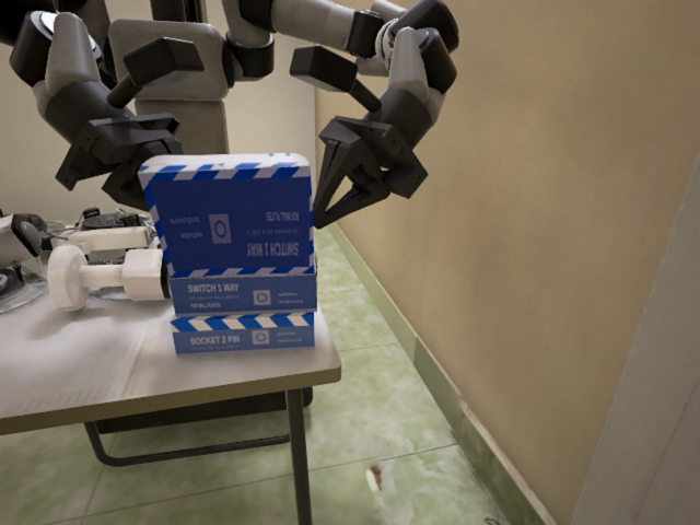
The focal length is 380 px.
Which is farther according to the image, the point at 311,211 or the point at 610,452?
the point at 610,452

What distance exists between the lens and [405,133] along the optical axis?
344 millimetres

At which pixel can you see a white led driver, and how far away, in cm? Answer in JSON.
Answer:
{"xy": [92, 238], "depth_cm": 46.0}

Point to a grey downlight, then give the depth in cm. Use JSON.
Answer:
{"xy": [12, 290], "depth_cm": 41.1}

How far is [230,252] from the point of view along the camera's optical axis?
0.299 m

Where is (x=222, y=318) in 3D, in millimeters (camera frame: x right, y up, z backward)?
(-107, -47, -320)

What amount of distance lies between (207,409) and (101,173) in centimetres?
66.7

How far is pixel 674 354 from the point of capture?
294 millimetres

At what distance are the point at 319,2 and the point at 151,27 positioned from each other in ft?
1.015

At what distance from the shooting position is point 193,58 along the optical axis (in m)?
0.297

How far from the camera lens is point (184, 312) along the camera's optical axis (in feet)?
1.048

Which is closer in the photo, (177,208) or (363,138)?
(177,208)

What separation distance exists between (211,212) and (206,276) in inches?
2.47

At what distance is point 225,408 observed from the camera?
86.5 centimetres

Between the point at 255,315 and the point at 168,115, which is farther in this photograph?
the point at 168,115

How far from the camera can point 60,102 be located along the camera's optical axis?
30.2 cm

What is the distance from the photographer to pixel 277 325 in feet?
1.075

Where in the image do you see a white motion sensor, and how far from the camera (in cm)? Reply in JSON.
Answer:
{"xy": [65, 273], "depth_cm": 36.5}

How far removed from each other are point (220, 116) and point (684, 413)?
2.766ft

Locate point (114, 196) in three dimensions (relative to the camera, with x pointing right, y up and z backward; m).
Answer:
(-0.206, 0.058, -0.332)
